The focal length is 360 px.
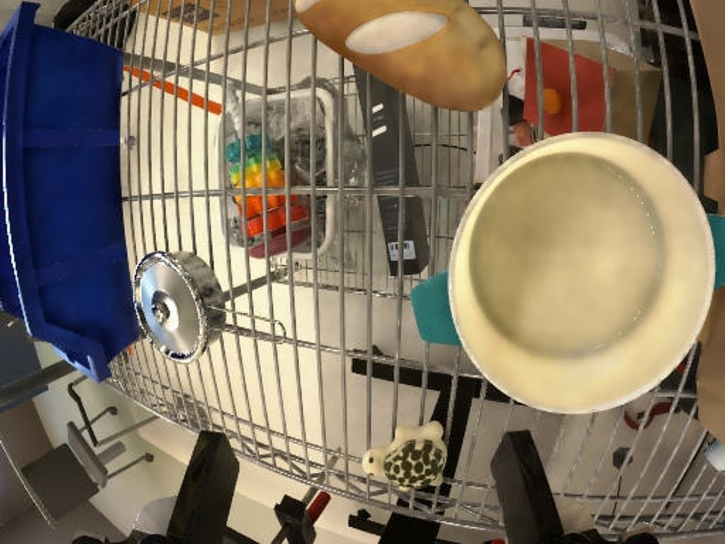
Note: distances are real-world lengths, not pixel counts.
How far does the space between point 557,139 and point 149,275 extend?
0.305 m

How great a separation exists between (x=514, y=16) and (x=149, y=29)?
1.450 m

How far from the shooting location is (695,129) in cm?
13.4

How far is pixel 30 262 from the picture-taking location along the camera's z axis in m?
0.211

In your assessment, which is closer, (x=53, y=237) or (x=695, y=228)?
(x=695, y=228)

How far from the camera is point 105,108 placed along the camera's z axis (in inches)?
10.75

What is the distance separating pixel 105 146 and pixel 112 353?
211 mm

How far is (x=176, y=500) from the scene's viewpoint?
75 millimetres

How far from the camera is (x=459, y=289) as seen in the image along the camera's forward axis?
16.5 cm

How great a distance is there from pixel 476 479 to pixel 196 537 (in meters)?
1.232

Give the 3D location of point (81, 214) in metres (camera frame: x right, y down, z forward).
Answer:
(-0.262, -0.054, 0.266)

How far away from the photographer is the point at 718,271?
0.348 feet

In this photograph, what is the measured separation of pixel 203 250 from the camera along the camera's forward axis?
125.1 cm

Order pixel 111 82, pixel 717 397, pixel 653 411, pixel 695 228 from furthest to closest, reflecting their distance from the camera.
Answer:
1. pixel 653 411
2. pixel 111 82
3. pixel 717 397
4. pixel 695 228

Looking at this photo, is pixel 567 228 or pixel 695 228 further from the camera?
pixel 567 228

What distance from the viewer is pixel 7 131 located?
0.172 metres

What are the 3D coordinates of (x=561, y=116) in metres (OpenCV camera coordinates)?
(0.211, -0.165, 0.323)
